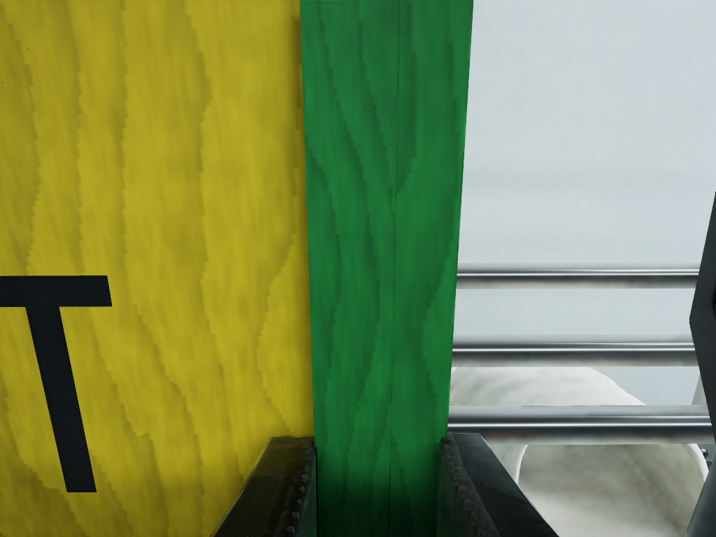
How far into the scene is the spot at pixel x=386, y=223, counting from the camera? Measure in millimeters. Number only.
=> 70
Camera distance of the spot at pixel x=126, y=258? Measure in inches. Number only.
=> 3.0
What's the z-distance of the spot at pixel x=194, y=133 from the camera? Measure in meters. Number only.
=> 0.071
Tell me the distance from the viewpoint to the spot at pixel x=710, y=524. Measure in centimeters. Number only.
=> 9.7
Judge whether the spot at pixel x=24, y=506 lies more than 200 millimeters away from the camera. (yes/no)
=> no
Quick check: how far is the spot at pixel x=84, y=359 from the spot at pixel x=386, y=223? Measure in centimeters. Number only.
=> 4.3
